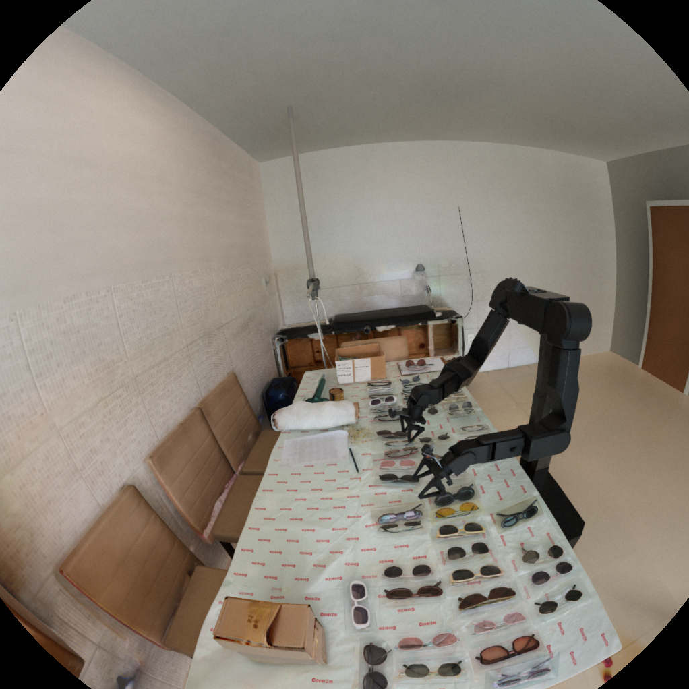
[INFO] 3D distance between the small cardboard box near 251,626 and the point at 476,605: 0.496 m
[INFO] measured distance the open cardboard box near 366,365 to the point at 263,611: 1.488 m
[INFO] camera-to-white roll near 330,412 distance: 1.363 m
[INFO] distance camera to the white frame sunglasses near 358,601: 0.520 m
